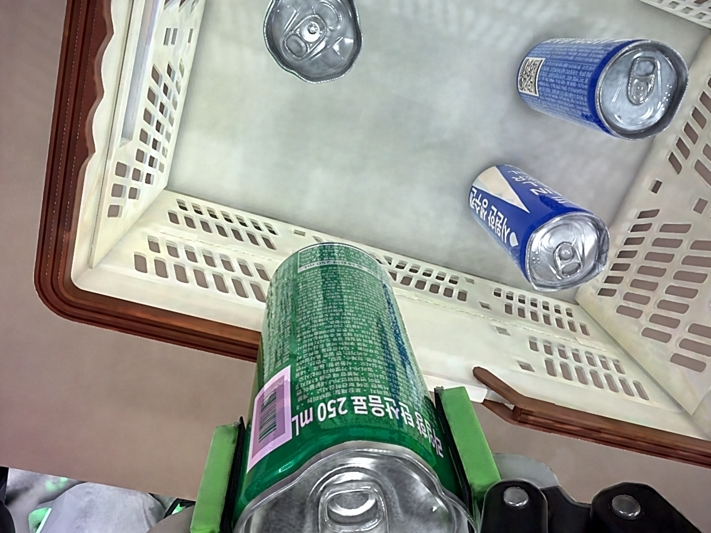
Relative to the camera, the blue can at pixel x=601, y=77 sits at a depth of 30 centimetres.
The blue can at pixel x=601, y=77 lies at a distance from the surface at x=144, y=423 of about 47 centimetres.
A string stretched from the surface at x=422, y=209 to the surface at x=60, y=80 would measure 30 centimetres.
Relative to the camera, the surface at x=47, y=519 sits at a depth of 66 centimetres.
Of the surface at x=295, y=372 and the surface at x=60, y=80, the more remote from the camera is the surface at x=60, y=80.
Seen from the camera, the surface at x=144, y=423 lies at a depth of 53 centimetres.
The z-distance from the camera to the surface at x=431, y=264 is 47 centimetres.
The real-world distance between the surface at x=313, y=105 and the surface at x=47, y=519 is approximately 58 centimetres.
